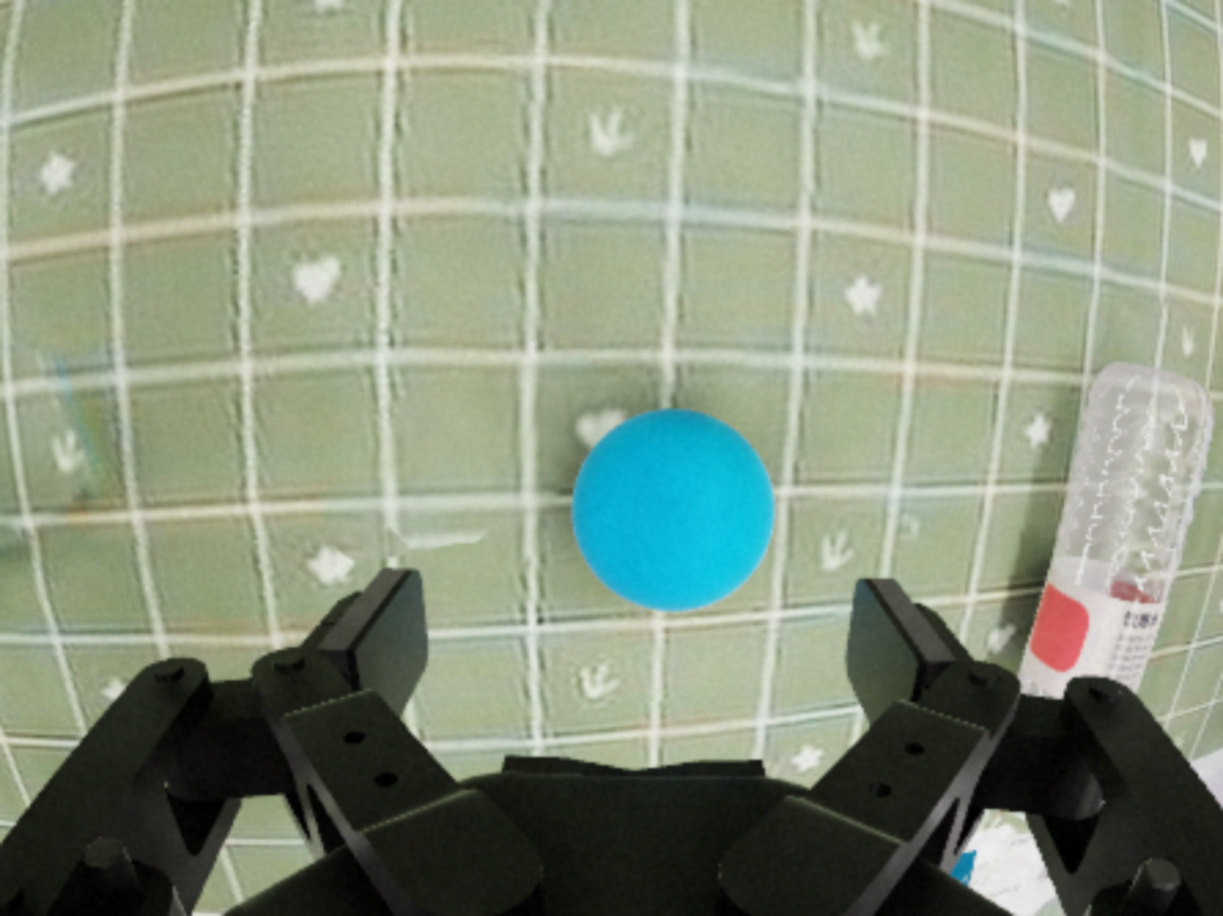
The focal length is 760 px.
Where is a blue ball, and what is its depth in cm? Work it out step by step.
Position in the image: (684, 486)
Opposite edges: (602, 439), (744, 581)
Apparent span = √((744 − 602)² + (581 − 439)²) = 201 px
True span ≈ 5.9 cm
Distance = focal length × true span / apparent span = 760 × 5.9 / 201 = 22.3 cm
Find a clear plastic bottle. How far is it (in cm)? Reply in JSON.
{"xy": [1087, 601], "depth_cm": 27.6}
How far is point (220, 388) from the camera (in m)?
0.223
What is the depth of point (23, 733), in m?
0.240
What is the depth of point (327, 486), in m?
0.241
